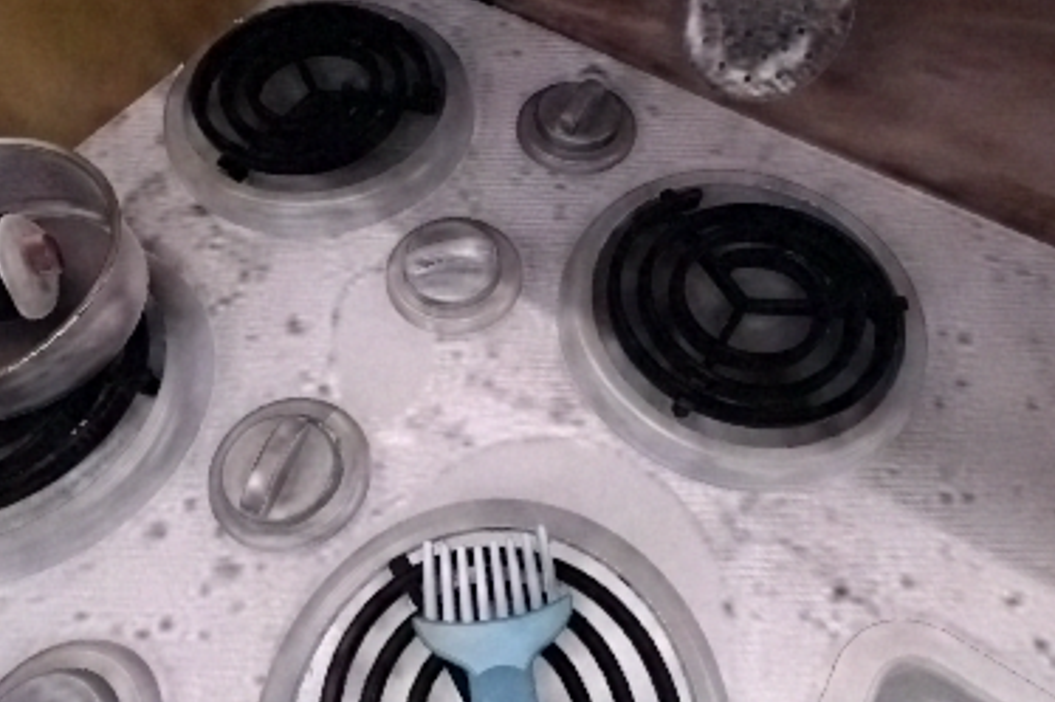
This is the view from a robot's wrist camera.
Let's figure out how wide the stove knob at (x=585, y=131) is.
3.8 cm
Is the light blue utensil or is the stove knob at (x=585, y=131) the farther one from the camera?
the stove knob
